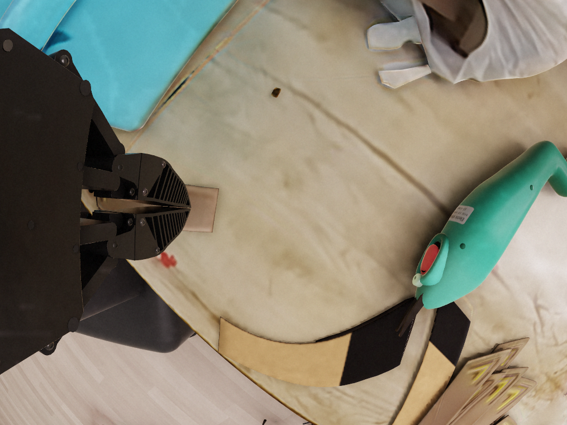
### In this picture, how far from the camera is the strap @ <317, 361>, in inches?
8.3 inches

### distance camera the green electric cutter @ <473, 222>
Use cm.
16.2 centimetres

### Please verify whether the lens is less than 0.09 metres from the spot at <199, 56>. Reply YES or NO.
NO

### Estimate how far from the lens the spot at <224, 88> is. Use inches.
8.8 inches

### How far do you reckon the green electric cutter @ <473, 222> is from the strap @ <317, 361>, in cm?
16.0 centimetres

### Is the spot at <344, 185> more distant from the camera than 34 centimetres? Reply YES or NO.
NO

